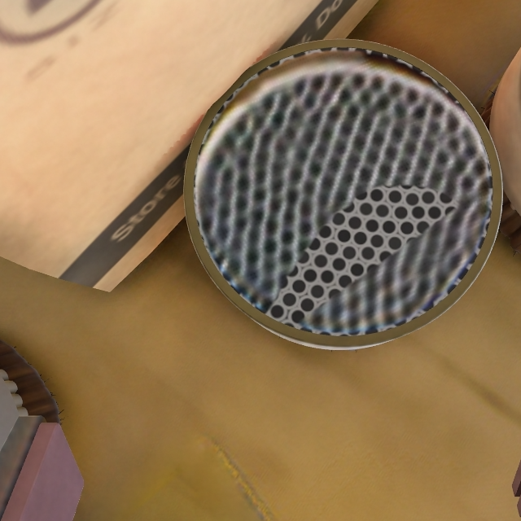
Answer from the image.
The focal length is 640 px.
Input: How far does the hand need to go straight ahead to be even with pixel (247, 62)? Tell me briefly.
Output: Something like 0.078 meters.
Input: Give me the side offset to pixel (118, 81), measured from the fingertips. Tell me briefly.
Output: About 0.035 meters to the left, I think.
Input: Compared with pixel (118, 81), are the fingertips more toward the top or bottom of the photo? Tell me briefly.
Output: The fingertips are closer to the bottom edge than pixel (118, 81).
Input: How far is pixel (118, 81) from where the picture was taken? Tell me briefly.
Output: 0.124 meters from the camera.
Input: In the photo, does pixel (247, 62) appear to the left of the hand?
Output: yes
